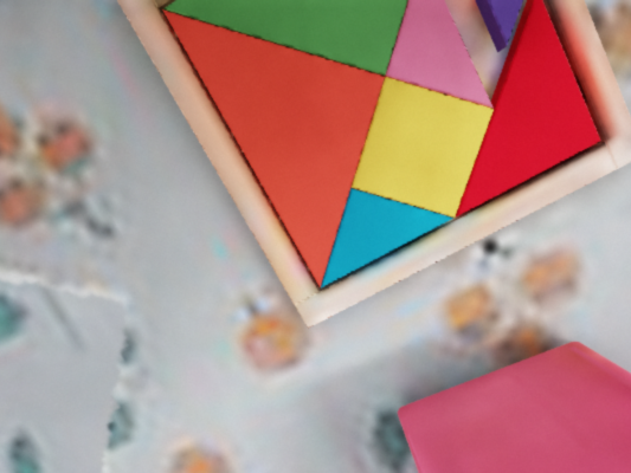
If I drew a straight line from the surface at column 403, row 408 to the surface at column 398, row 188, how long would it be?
8.0 cm
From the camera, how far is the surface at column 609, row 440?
8.7 cm
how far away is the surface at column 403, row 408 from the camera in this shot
12.4 cm
